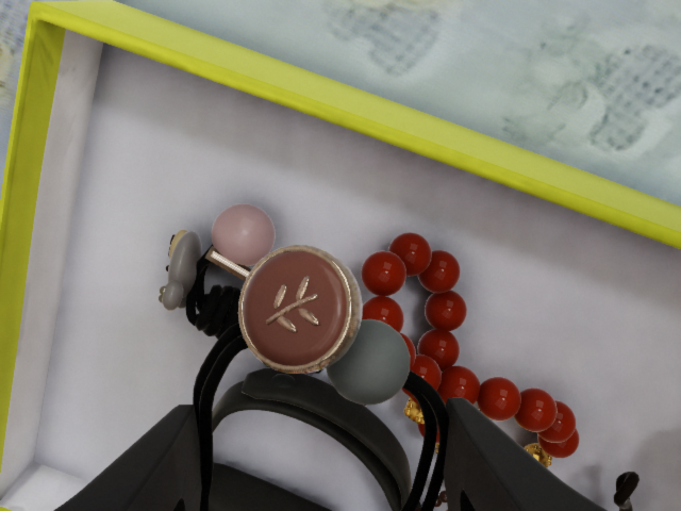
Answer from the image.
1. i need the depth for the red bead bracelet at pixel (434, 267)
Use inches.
6.5 in.
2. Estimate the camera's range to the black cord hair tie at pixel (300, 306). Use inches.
3.7 in.
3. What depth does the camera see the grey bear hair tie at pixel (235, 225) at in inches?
6.5 in.
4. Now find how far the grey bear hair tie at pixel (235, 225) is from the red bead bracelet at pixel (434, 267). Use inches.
1.9 in.
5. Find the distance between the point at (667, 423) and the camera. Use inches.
7.4 in.
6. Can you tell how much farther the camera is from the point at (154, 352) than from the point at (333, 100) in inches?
2.6 in.
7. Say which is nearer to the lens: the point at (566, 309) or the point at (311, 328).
The point at (311, 328).
